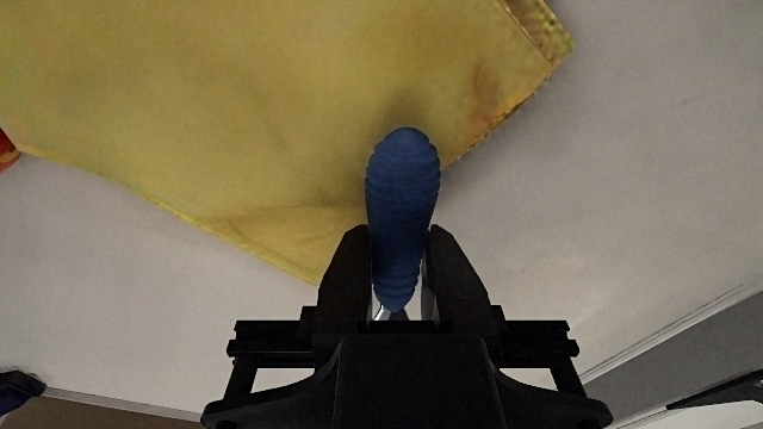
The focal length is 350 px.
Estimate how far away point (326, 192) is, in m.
0.14
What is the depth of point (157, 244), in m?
0.18
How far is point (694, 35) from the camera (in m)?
0.12
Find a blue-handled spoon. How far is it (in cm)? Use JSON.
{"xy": [397, 169], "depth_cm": 9.6}
